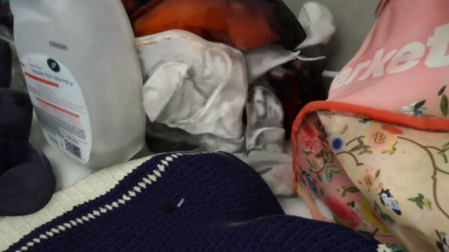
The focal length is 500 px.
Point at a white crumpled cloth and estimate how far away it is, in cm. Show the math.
Position in the image: (192, 83)
Opposite edges: (142, 76), (247, 90)
Apparent size = √((247 - 142)² + (90 - 76)²) = 106 px
Real size ≈ 13.7 cm
Distance from the camera = focal length × real size / apparent size = 500 × 13.7 / 106 = 64.6 cm
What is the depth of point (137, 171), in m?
0.625
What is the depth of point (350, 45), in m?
0.773
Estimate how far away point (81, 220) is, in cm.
60.0
